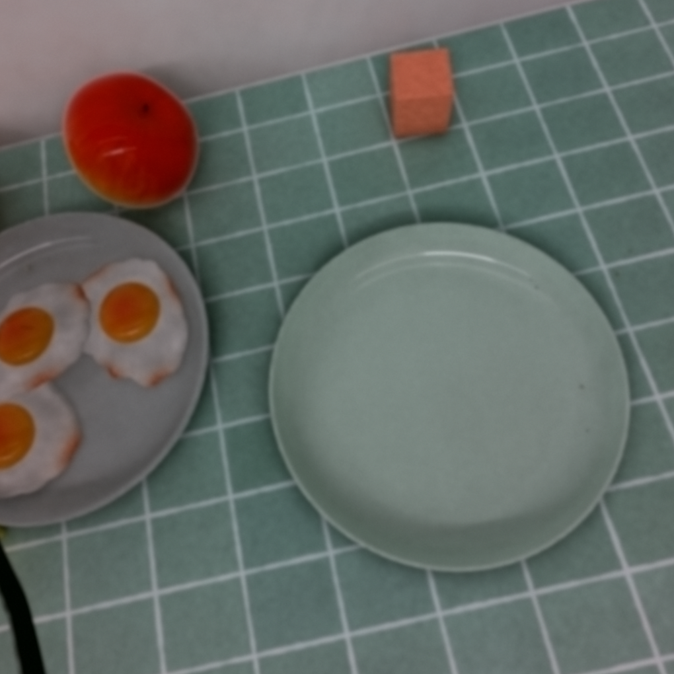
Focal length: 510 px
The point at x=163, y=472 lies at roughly 28 cm from the camera.
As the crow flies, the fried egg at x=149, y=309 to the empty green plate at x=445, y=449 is 18 cm.
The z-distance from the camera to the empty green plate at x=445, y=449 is 27 cm.
